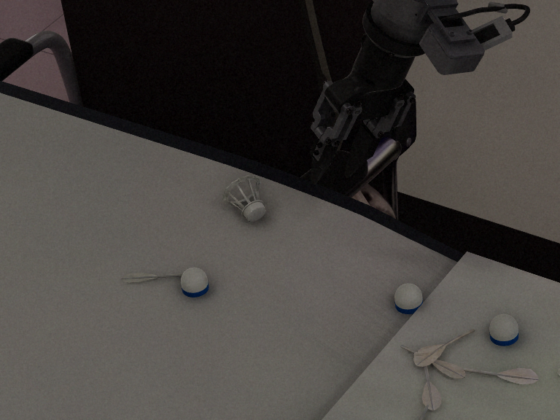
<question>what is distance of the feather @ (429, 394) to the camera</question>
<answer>1.75 meters</answer>
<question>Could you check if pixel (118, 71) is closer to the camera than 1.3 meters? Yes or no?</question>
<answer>no</answer>
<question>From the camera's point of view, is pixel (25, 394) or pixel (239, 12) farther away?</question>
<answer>pixel (239, 12)</answer>
